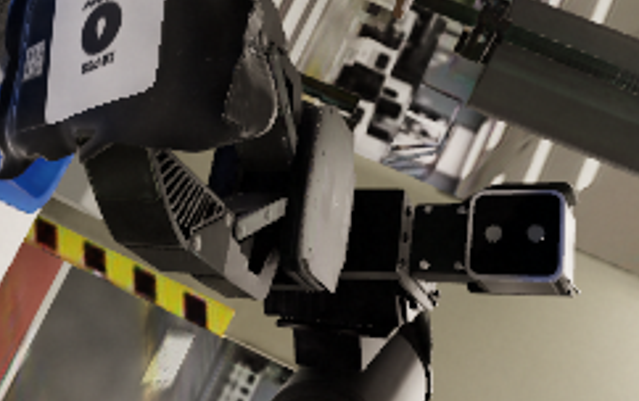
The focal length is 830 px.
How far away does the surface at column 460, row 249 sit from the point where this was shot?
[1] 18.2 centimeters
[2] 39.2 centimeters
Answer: 2
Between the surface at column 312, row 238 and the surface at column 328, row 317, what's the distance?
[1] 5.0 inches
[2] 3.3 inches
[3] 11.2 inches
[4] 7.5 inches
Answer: 1
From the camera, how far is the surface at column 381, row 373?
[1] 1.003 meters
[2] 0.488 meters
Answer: 2
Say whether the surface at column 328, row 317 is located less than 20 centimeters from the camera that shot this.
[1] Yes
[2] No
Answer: 2
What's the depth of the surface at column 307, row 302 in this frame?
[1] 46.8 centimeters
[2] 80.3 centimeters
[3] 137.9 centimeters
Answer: 1
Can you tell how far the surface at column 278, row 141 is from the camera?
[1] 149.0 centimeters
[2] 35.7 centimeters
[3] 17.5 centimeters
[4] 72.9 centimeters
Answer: 2
